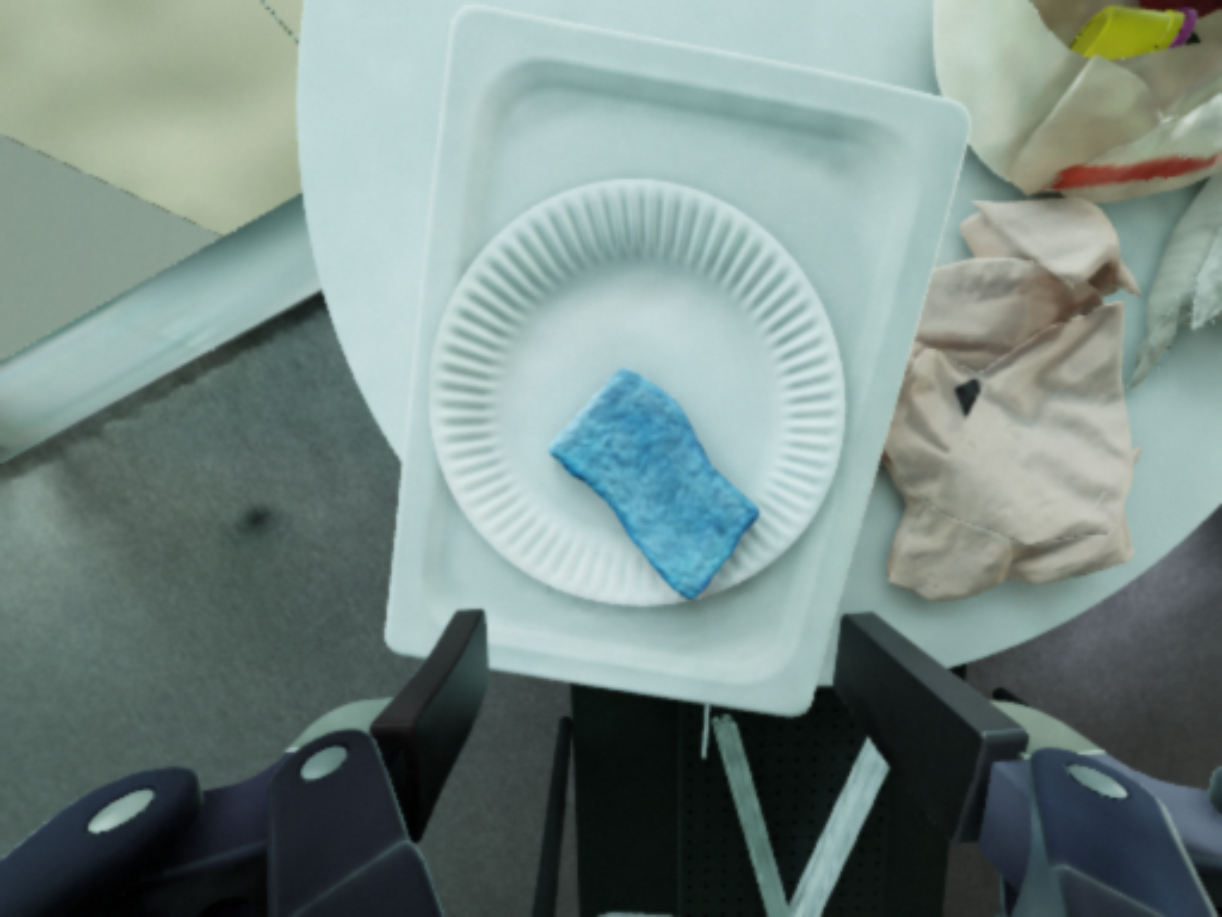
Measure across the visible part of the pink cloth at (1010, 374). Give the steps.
Actual size ≈ 33.7 cm
Opposite edges: (1010, 203), (1010, 580)
Apparent size = 580 - 203 = 377 px
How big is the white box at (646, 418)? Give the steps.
Actual size ≈ 35.0 cm
Opposite edges: (596, 687), (715, 50)
Apparent size = √((715 - 596)² + (687 - 50)²) = 648 px
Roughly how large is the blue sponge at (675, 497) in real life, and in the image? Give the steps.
Actual size ≈ 11.1 cm
Opposite edges: (589, 401), (729, 557)
Apparent size = √((729 - 589)² + (557 - 401)²) = 210 px
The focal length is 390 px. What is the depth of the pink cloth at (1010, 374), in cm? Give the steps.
Distance from the camera = focal length × actual size / apparent size = 390 × 33.7 / 377 = 34.9 cm
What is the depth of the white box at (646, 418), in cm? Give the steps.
Distance from the camera = focal length × actual size / apparent size = 390 × 35.0 / 648 = 21.1 cm
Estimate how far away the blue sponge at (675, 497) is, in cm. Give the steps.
Distance from the camera = focal length × actual size / apparent size = 390 × 11.1 / 210 = 20.6 cm
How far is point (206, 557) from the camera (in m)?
1.163
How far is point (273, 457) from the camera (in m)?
1.126
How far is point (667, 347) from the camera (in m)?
0.215
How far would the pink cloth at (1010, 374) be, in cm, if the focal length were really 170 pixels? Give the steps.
Distance from the camera = focal length × actual size / apparent size = 170 × 33.7 / 377 = 15.2 cm
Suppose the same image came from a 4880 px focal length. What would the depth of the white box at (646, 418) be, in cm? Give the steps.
Distance from the camera = focal length × actual size / apparent size = 4880 × 35.0 / 648 = 263.6 cm
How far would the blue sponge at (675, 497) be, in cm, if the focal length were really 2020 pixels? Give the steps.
Distance from the camera = focal length × actual size / apparent size = 2020 × 11.1 / 210 = 106.8 cm
